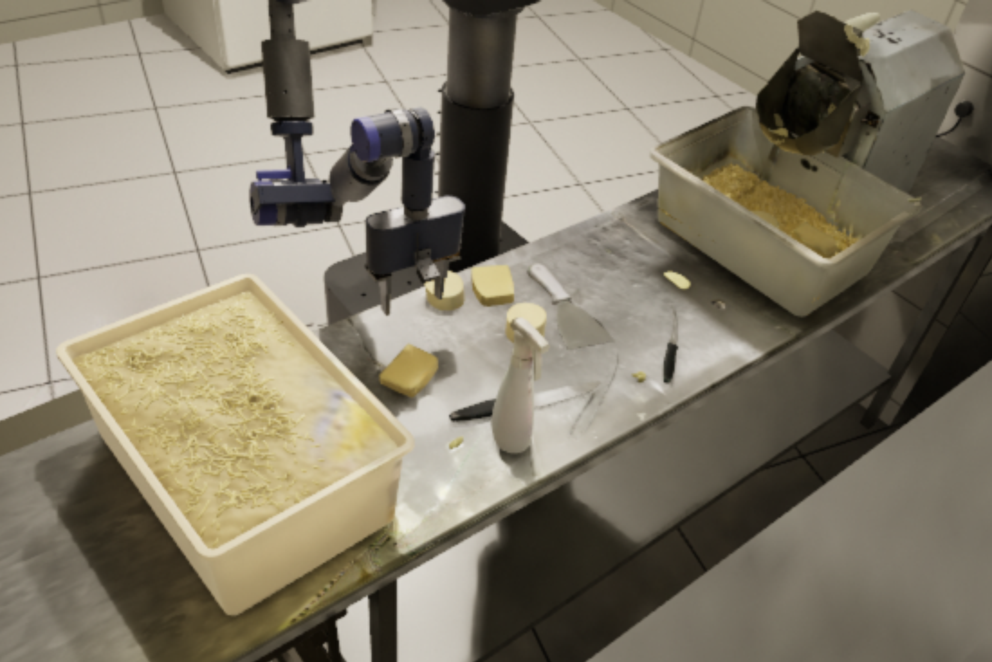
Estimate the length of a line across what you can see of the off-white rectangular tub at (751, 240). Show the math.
Actual size ≈ 46.9 cm
Edges: (680, 135), (872, 267)
Size in the image = √((872 - 680)² + (267 - 135)²) = 233 px
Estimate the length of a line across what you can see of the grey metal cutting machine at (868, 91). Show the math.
Actual size ≈ 31.8 cm
Edges: (846, 158), (894, 16)
Size in the image = √((894 - 846)² + (158 - 16)²) = 150 px
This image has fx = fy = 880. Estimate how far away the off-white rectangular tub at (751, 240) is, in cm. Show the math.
Distance from the camera = focal length × actual size / size in the image = 880 × 46.9 / 233 = 177.1 cm
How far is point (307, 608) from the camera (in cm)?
115.5
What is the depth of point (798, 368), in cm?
250.2
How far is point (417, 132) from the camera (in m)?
1.207
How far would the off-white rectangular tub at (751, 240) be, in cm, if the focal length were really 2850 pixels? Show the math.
Distance from the camera = focal length × actual size / size in the image = 2850 × 46.9 / 233 = 573.7 cm
